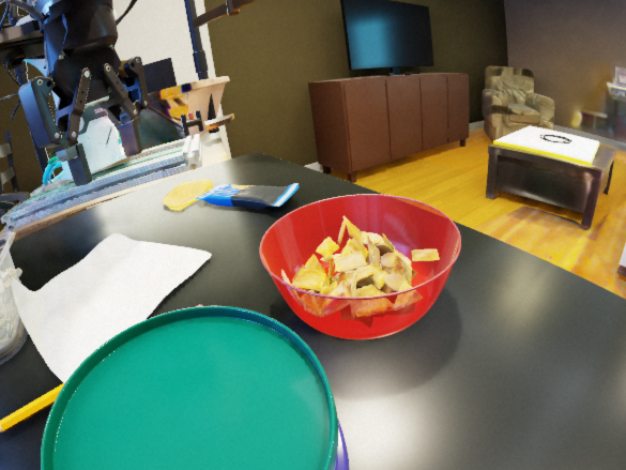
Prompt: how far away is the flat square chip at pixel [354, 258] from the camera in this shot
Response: 208mm

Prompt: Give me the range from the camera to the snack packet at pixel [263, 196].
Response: 352mm

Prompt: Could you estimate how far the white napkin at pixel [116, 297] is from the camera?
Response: 237mm

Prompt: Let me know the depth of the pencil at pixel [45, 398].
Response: 132mm

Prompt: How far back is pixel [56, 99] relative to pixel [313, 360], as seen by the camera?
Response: 401mm

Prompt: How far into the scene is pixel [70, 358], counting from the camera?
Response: 172mm

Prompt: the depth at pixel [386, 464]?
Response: 110mm

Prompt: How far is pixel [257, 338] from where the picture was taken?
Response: 99mm

